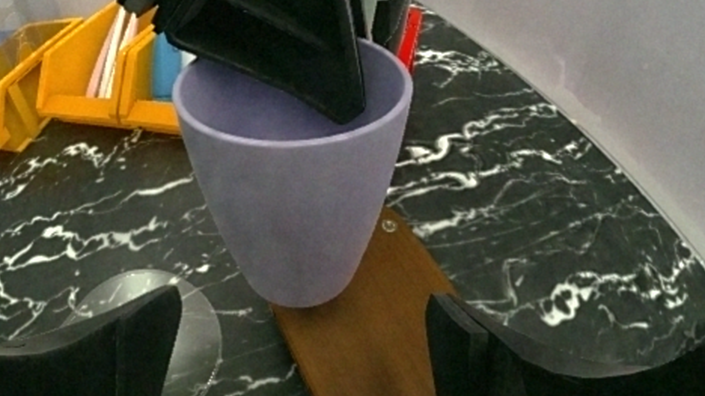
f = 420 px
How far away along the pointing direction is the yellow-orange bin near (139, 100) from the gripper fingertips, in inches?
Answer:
~9.4 inches
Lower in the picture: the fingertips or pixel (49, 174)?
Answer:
The fingertips
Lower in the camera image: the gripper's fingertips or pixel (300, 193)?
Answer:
The gripper's fingertips
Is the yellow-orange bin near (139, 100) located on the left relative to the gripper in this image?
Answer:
Yes
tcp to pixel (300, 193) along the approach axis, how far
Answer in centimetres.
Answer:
~0.7 centimetres
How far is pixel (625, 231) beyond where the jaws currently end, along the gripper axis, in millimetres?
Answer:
~127 millimetres
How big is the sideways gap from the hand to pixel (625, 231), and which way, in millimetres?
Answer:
262 millimetres to the right
